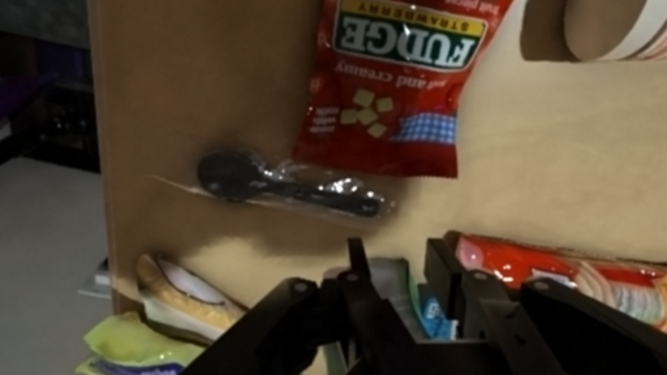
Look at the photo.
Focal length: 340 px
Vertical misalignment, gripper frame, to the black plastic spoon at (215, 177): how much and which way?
Up: 0.025 m

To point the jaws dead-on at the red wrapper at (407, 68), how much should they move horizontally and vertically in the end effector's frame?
Right: 0.009 m and up: 0.092 m

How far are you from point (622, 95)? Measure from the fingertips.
0.185 m

